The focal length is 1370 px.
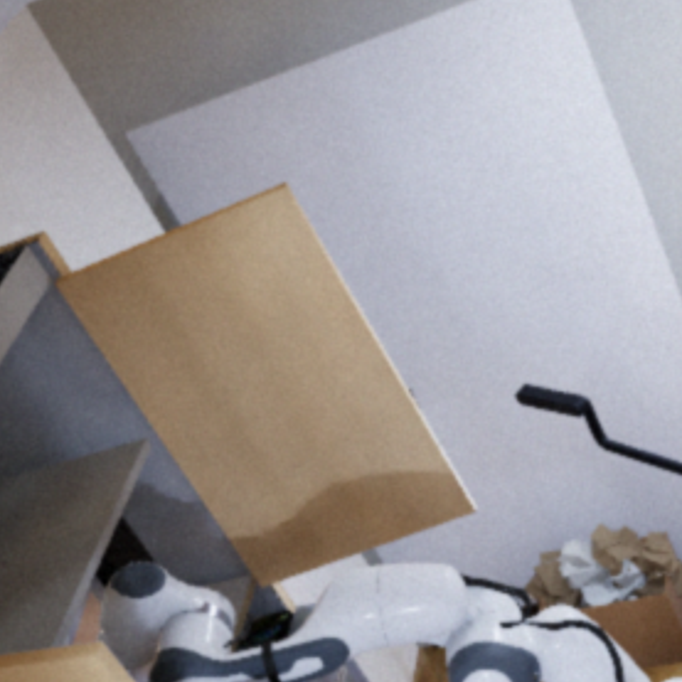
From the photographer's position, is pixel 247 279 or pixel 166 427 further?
pixel 166 427

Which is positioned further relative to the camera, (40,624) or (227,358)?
(227,358)

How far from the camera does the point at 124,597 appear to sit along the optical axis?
1783 mm

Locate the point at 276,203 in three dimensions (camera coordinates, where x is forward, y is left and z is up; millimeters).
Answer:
(1996, 91, 196)

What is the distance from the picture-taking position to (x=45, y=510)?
219.8 centimetres

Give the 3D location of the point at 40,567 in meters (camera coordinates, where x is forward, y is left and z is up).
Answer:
(2.062, 0.449, -0.340)

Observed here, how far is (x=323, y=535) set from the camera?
2309 millimetres

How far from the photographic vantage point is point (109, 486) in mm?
2169

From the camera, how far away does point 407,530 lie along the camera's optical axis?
2299 millimetres

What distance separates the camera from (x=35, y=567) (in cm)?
206.8

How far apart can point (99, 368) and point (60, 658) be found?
0.944 m

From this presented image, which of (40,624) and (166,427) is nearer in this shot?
(40,624)

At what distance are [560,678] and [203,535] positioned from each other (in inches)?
30.83

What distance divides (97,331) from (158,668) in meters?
0.581

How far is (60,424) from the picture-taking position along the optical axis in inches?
89.03

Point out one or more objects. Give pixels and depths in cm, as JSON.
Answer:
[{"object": "wooden cabinet door", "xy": [289, 481], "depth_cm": 225.1}]

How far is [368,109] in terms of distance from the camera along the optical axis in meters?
3.552

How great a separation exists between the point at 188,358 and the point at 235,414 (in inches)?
4.87
